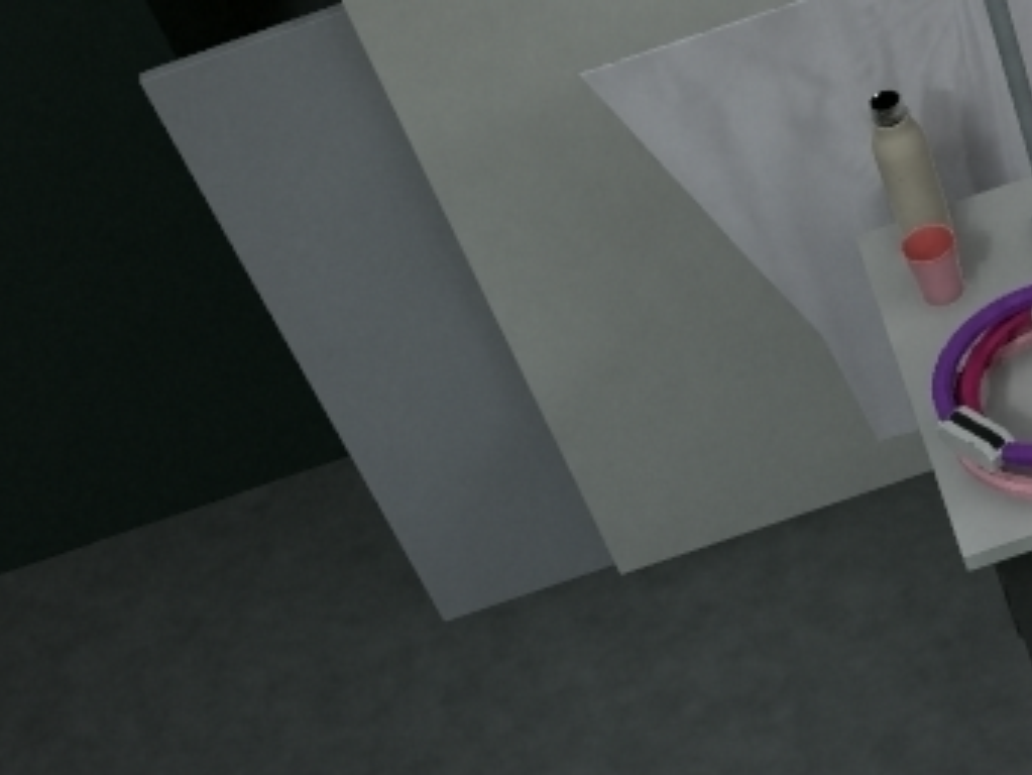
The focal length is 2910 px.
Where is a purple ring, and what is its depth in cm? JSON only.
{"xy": [997, 446], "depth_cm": 316.4}
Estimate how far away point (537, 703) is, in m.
4.235
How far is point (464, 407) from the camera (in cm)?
409.1
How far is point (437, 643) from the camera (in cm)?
437.0
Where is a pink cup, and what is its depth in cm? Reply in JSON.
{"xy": [942, 283], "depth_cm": 344.4}
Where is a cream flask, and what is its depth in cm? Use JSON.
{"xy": [906, 189], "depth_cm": 345.8}
